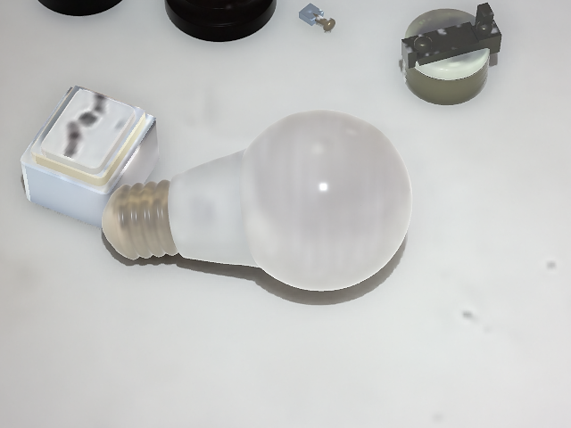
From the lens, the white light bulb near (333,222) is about 695 mm away.
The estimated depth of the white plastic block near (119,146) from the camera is 744 mm.
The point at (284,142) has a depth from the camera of 704 mm.
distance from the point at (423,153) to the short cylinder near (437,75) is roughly 29 mm
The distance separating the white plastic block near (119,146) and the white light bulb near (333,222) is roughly 91 mm.
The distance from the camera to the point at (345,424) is 707 mm.
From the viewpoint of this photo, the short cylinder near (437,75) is 776 mm away.
